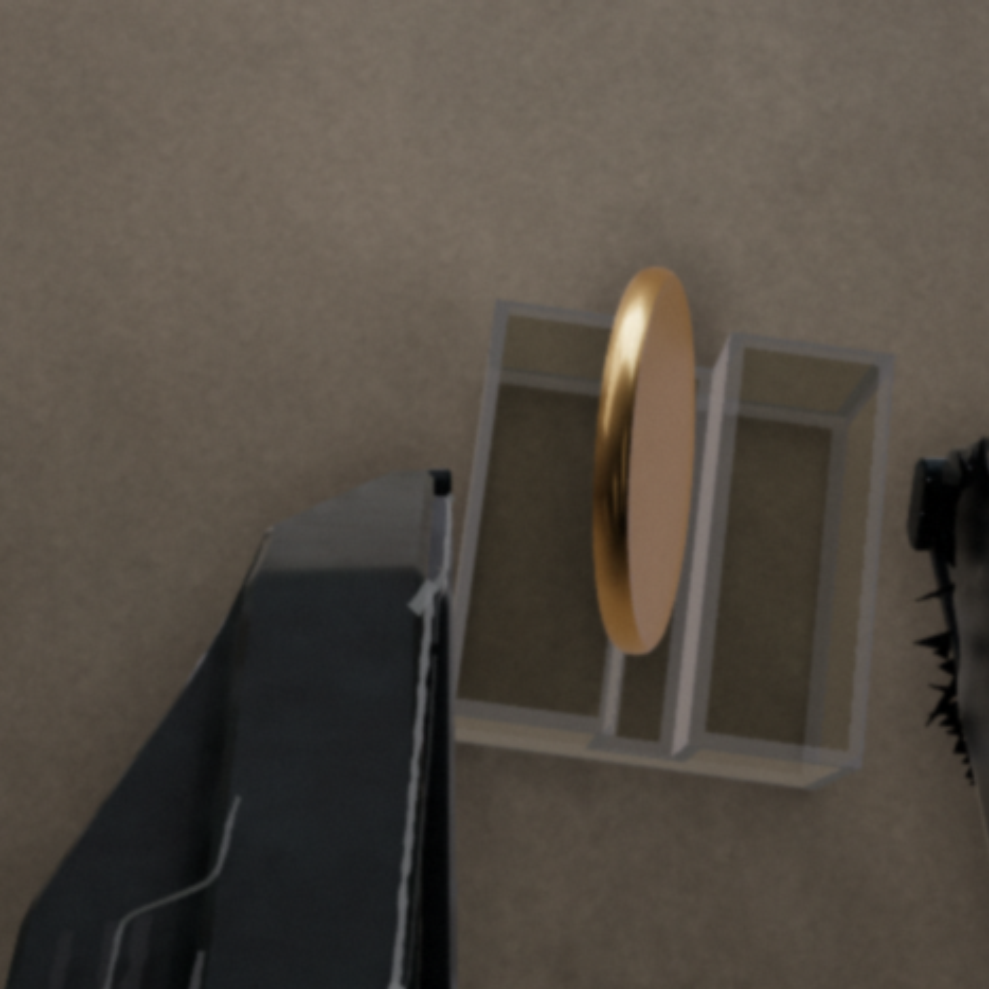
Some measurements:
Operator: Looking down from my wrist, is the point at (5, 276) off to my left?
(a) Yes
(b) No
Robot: a
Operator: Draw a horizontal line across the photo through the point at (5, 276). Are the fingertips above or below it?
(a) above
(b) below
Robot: b
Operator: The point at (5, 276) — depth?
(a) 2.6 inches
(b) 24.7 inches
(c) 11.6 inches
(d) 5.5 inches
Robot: d
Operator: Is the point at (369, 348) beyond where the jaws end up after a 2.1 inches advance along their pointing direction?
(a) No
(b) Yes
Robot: a
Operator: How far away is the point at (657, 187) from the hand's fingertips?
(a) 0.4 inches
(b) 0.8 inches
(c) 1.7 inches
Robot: c
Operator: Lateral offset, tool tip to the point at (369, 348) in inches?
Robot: Left: 0.8 inches.
